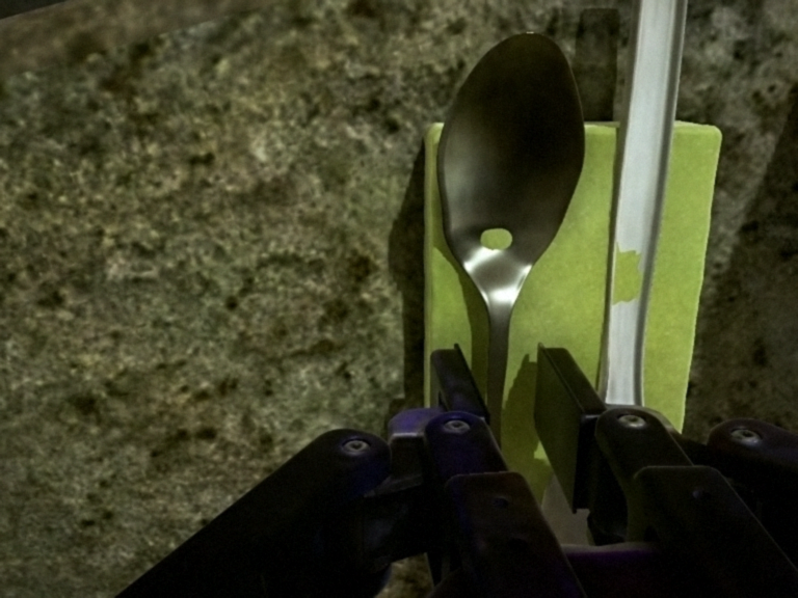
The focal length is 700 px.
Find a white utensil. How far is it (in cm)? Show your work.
Position in the image: (658, 102)
Endpoints: (612, 198), (664, 203)
Size in pixels = sqrt((664 - 612)^2 + (203 - 198)^2) = 52 px
True size ≈ 1.2 cm
Depth = focal length * true size / size in pixels = 700 * 1.2 / 52 = 16.2 cm
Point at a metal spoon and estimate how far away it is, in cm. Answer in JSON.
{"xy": [507, 174], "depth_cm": 15.8}
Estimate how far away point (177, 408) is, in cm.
19.9
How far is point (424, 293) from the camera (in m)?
0.191
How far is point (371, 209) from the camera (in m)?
0.184
